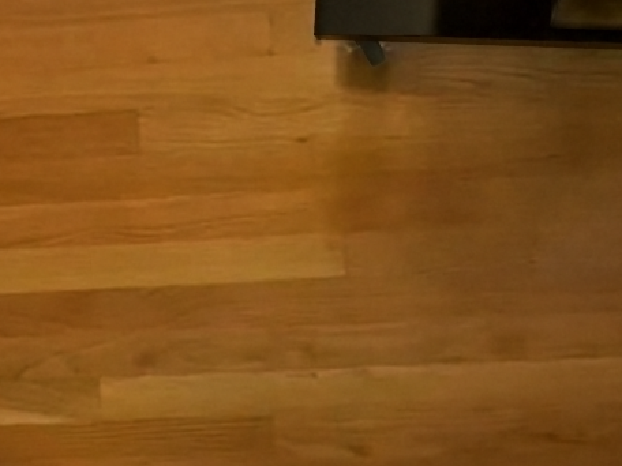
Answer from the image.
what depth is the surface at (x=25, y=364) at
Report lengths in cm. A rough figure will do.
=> 131 cm
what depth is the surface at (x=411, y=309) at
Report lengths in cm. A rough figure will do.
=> 124 cm
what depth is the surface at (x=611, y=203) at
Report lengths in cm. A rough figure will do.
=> 120 cm
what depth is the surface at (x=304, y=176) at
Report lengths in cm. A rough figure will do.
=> 126 cm
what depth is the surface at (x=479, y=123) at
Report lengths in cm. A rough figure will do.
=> 123 cm
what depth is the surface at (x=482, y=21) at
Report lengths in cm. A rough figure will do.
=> 109 cm
